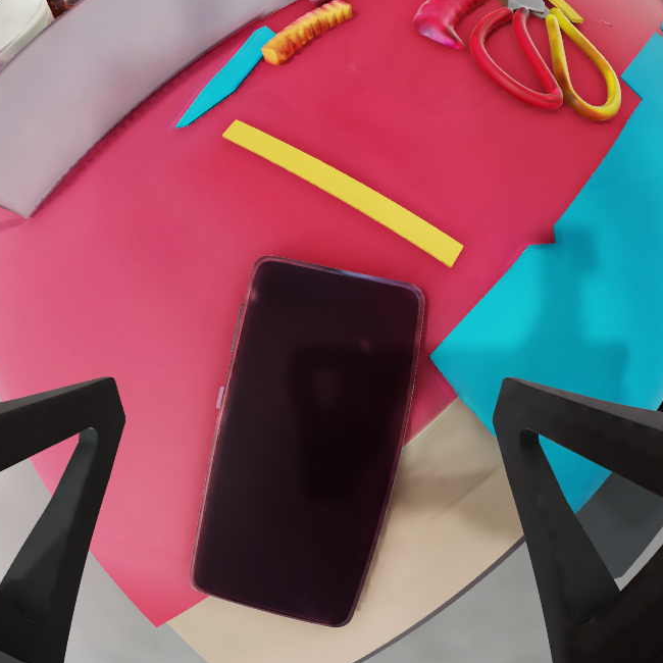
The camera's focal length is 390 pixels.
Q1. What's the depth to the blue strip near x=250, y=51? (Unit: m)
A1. approximately 0.196 m

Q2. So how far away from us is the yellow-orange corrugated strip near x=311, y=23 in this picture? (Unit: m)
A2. approximately 0.187 m

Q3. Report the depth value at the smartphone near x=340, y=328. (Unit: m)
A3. approximately 0.165 m

